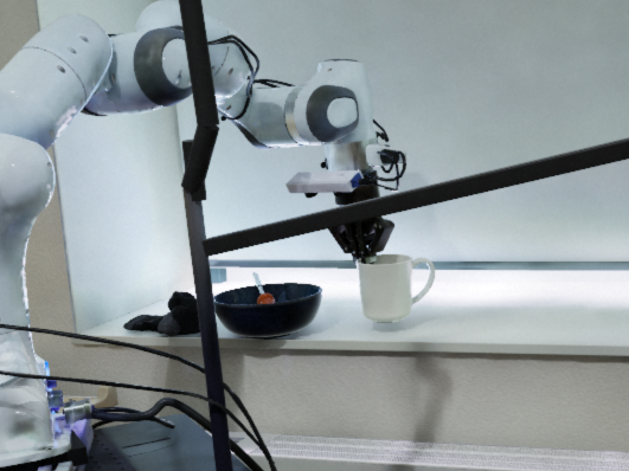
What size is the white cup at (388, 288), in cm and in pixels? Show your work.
Actual span ≈ 12.3 cm
Edge pixels: (358, 288), (431, 288)
Span in the image = 431 − 358 = 73 px
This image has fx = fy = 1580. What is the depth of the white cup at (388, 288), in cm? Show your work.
Distance from the camera = focal length × actual span / span in the image = 1580 × 12.3 / 73 = 266.2 cm
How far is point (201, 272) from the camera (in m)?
1.879
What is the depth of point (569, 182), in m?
2.732
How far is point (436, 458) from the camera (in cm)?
244.2
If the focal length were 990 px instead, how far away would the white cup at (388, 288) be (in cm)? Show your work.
Distance from the camera = focal length × actual span / span in the image = 990 × 12.3 / 73 = 166.8 cm
